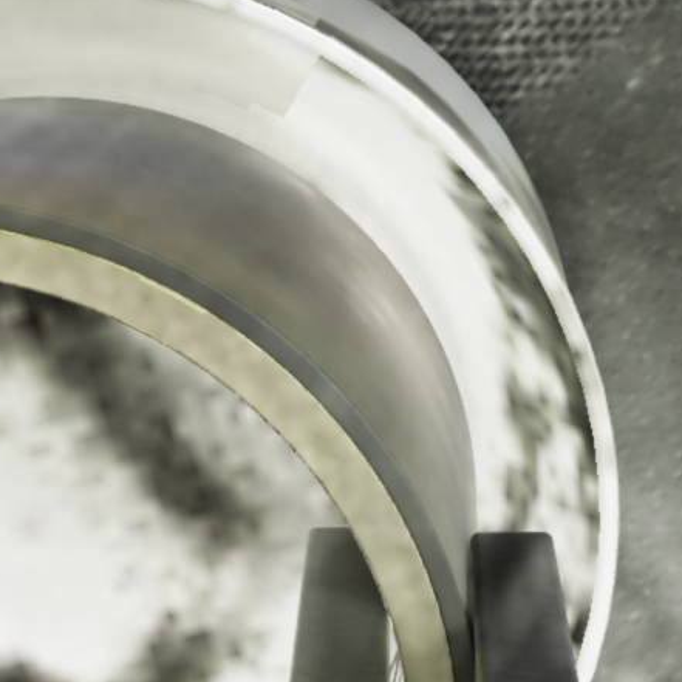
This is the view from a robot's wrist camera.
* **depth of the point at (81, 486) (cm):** 20.5
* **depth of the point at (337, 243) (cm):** 16.0
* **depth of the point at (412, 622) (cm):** 13.1
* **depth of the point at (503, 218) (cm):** 16.8
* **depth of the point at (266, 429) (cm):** 20.2
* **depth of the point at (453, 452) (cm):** 15.5
